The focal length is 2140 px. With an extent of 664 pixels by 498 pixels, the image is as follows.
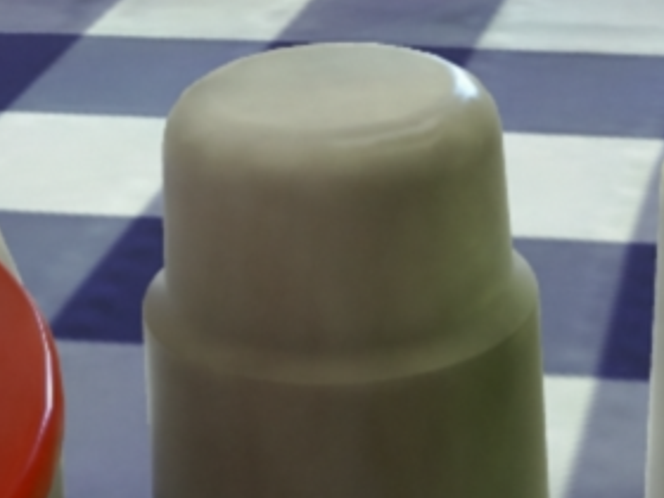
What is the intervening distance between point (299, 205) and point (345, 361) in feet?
0.048

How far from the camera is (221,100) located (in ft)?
0.624

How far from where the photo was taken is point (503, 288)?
19.4cm

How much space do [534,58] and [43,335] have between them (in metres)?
0.284

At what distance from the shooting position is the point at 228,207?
18.4 centimetres

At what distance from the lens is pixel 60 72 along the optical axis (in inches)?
16.22

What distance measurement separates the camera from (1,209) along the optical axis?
0.352 meters

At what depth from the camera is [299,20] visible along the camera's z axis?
0.434 m

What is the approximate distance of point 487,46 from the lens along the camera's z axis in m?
0.414

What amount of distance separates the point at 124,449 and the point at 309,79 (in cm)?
9.7

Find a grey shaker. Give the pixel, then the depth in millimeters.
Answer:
[297,447], 187 millimeters

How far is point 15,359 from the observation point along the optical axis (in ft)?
0.418

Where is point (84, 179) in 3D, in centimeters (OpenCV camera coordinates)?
(-4.2, -1.2, 36.2)

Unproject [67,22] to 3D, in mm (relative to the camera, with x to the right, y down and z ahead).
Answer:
(-54, -46, 440)
